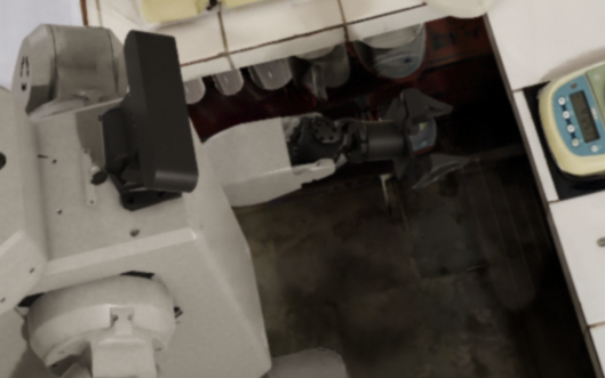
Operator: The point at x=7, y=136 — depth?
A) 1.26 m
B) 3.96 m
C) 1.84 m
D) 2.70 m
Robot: A
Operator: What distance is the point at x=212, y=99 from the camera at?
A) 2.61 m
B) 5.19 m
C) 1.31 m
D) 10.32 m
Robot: A
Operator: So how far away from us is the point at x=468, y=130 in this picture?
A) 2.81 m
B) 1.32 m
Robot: A
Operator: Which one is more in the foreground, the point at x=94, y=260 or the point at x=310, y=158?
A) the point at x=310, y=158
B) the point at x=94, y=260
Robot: B
